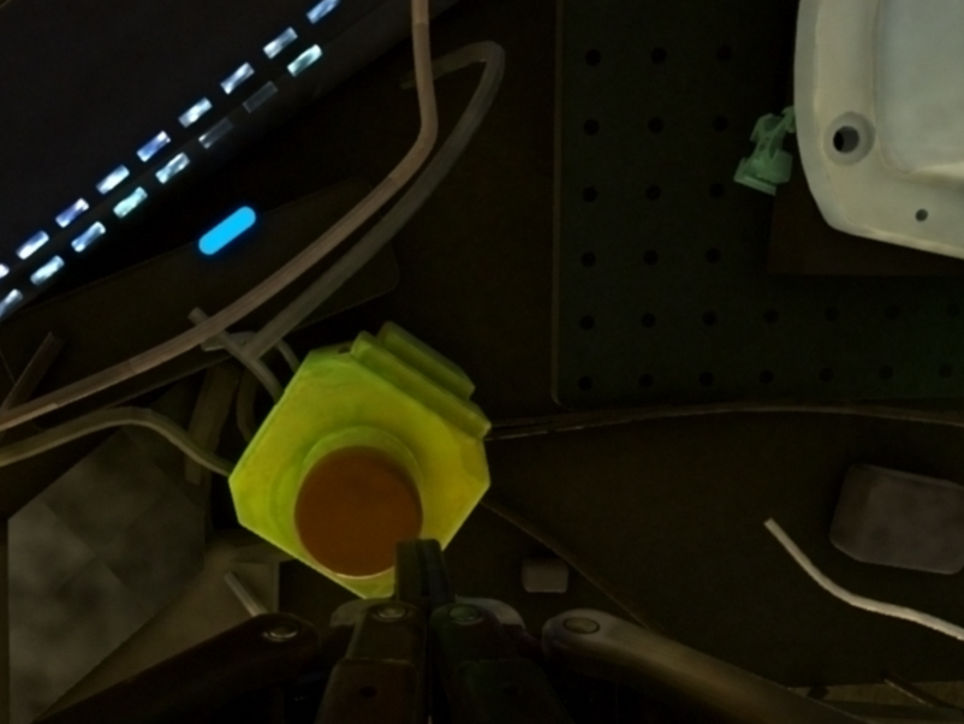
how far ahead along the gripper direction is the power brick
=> 12.7 cm.
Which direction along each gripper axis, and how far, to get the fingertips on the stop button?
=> 1.1 cm to the left / 2.1 cm up / 7.2 cm forward.
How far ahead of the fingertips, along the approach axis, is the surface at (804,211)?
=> 9.2 cm.
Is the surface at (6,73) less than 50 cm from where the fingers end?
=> Yes.
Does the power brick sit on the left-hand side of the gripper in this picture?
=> No.
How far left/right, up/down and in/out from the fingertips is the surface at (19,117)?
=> 12.4 cm to the left / 12.2 cm up / 7.1 cm forward.
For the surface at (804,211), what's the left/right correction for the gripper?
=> 14.0 cm to the right.
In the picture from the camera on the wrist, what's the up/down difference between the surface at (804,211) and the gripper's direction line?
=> 9.5 cm up.
